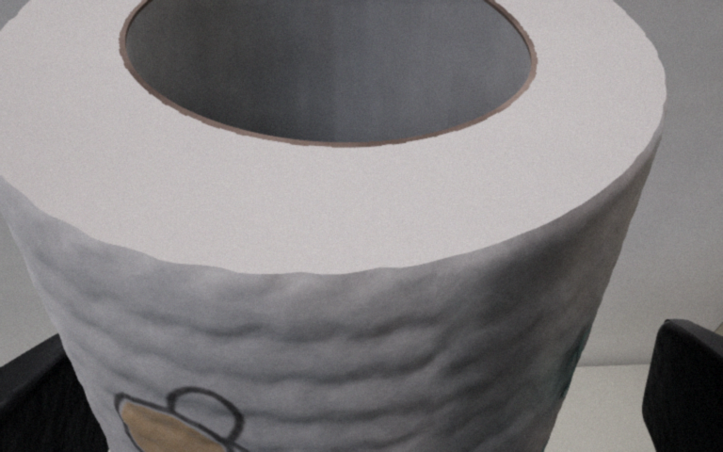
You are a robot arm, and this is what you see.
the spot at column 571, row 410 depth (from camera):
30.3 inches
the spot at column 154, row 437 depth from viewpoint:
2.8 inches
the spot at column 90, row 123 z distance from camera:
2.4 inches
